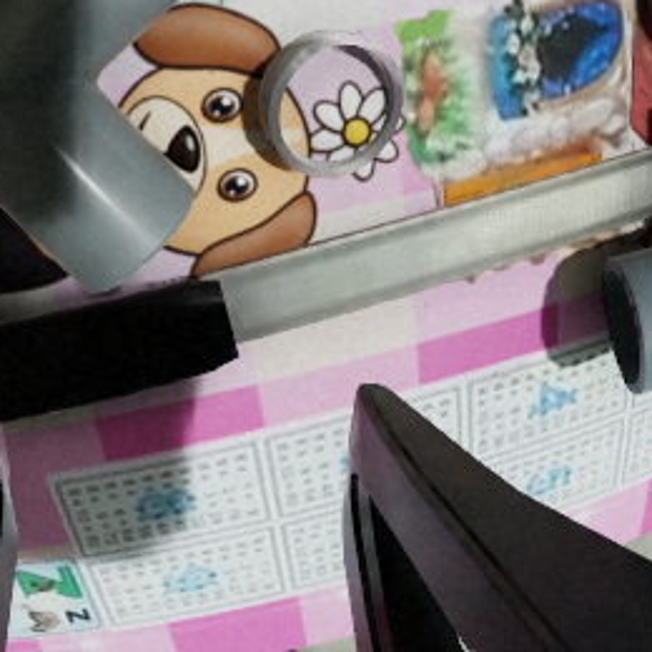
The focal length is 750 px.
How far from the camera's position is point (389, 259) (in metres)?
0.156

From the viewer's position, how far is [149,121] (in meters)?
0.135

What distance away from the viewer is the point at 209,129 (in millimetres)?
138

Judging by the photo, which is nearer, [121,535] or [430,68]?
[430,68]

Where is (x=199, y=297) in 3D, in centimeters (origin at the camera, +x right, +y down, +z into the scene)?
(-2.4, -0.5, 14.4)

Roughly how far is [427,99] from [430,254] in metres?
0.033

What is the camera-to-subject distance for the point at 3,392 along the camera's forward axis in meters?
0.142

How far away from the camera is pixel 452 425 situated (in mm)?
186

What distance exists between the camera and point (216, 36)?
0.428 ft

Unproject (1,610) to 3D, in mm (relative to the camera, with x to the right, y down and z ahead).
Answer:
(-40, 38, 86)

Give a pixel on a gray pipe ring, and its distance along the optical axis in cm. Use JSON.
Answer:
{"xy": [297, 56], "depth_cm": 12.4}

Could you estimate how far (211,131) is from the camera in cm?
13.9

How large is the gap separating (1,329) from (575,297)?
131 mm

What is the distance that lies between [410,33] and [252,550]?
0.431ft

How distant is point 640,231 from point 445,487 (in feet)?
0.417

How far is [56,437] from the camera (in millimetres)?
162
